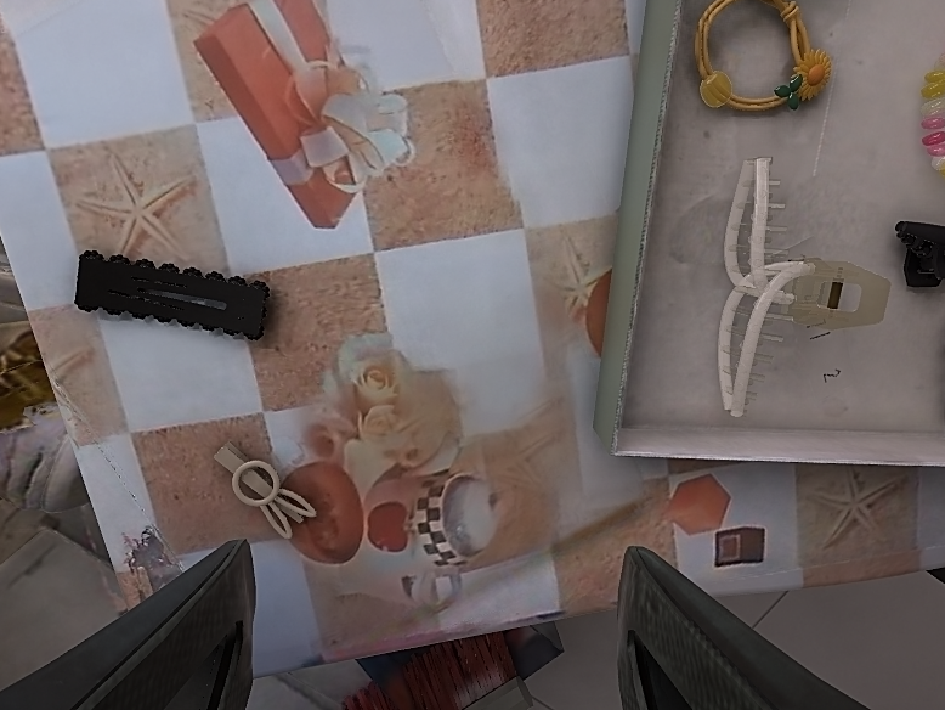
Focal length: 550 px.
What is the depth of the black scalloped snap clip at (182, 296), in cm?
23.8
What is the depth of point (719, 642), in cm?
6.4
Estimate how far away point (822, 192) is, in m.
0.25
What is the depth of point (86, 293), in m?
0.24
